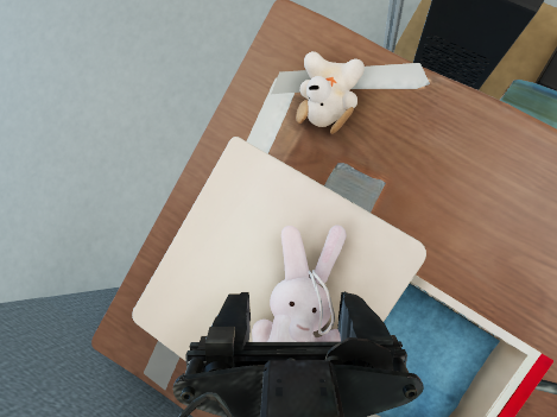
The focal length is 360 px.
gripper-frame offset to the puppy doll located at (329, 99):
right by 3.1 cm / up by 11.5 cm / forward by 15.3 cm
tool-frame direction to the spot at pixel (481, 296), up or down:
down
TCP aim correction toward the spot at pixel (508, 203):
right by 18.5 cm / up by 3.1 cm
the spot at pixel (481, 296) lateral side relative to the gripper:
right
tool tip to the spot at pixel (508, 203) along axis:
12.1 cm
